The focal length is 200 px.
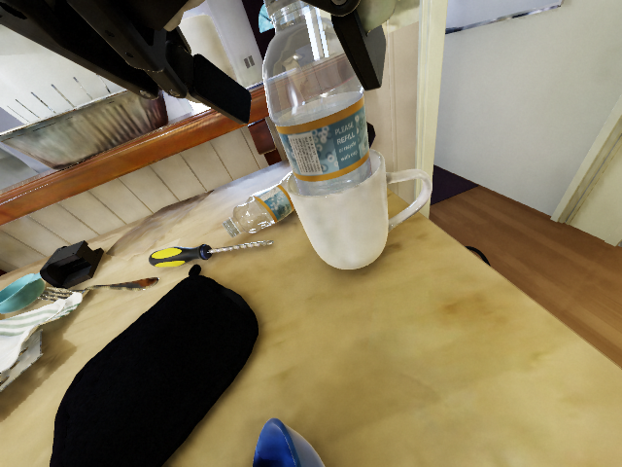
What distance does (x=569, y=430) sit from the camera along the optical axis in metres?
0.102

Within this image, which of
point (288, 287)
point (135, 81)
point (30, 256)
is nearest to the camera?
point (135, 81)

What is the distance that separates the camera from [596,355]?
0.118 m

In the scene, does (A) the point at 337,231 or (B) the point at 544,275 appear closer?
(A) the point at 337,231

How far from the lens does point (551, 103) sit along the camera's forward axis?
100.5cm

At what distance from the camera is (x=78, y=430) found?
165mm

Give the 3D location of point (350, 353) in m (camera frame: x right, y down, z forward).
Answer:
(0.030, 0.092, 0.156)

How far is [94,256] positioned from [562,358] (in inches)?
25.25

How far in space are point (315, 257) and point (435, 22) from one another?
620 mm

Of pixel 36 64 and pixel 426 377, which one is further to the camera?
pixel 36 64

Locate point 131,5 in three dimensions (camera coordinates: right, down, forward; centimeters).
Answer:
(-5.8, -7.4, 6.7)

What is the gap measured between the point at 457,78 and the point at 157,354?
2.046 m

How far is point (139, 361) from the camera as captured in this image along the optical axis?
0.646 feet

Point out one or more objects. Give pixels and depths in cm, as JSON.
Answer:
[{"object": "black pot holder", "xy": [183, 366], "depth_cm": 17.9}, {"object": "aluminium tray", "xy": [62, 145], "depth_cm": 31.0}, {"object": "clear bottle", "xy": [253, 211], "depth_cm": 28.0}, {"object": "white green striped towel", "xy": [20, 329], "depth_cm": 30.2}]

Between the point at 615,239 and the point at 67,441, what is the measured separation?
1.828 meters

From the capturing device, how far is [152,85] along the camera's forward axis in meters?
0.111

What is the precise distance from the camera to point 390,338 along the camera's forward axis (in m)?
0.156

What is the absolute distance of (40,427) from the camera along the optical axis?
0.617 ft
